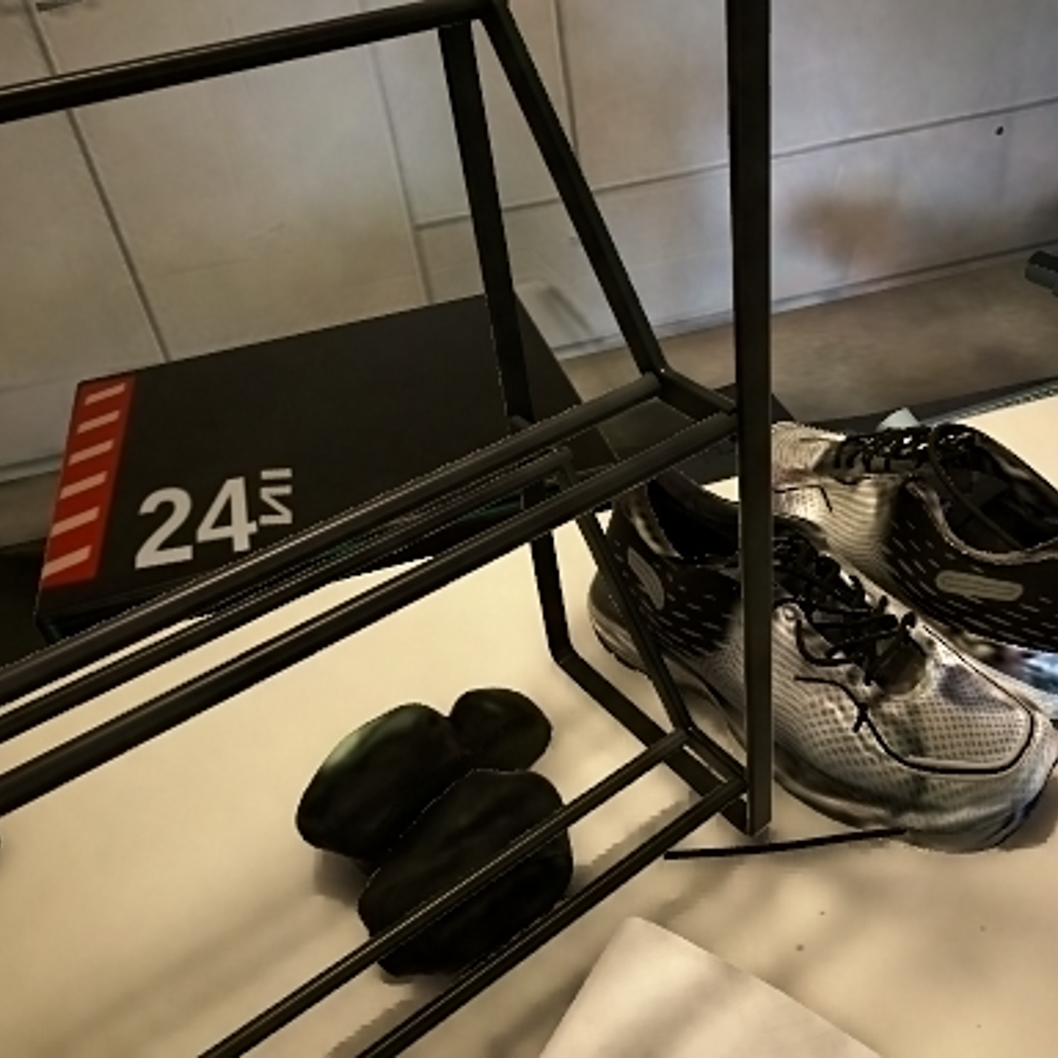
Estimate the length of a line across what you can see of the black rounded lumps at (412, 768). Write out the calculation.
True size ≈ 12.9 cm
Edges: (306, 842), (521, 694)
Size in the image = √((521 - 306)² + (842 - 694)²) = 261 px
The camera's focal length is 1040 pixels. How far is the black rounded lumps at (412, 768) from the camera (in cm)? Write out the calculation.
Distance from the camera = focal length × true size / size in the image = 1040 × 12.9 / 261 = 51.4 cm
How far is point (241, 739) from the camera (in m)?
0.586
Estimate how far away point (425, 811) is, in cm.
49.7
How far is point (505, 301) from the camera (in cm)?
48.0
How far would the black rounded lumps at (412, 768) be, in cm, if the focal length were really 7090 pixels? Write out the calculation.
Distance from the camera = focal length × true size / size in the image = 7090 × 12.9 / 261 = 350.4 cm
